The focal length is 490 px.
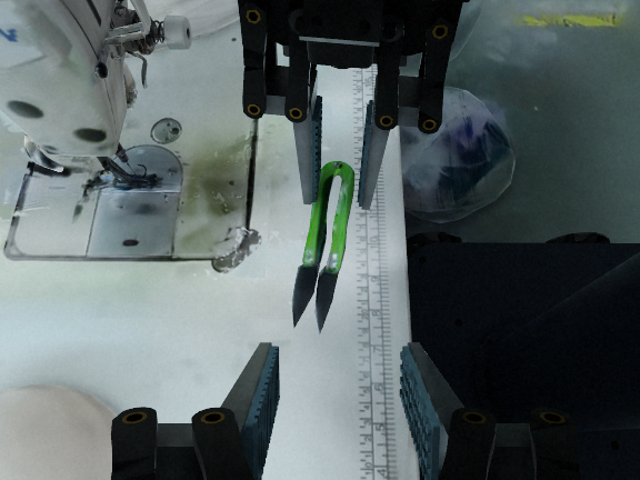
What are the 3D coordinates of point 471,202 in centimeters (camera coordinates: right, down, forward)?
(33.9, -8.3, 109.1)

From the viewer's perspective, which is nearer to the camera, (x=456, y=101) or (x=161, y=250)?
(x=161, y=250)

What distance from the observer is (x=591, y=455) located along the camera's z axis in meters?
0.731

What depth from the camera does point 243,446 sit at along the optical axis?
0.440 ft

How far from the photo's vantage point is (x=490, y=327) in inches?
31.89

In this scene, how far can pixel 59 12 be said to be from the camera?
22.4cm

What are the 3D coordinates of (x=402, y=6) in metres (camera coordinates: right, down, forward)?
(0.033, -0.092, 0.193)

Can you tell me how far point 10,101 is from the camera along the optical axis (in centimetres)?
27.1

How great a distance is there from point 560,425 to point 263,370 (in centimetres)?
9.4

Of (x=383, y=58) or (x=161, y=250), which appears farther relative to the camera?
(x=161, y=250)

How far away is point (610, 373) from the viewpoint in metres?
0.436

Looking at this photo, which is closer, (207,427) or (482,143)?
(207,427)

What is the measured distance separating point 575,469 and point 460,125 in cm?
107.2

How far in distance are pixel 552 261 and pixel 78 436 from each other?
782 millimetres

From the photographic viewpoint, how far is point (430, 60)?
0.672ft

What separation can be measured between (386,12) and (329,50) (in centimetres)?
3.7

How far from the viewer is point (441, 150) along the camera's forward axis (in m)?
1.076
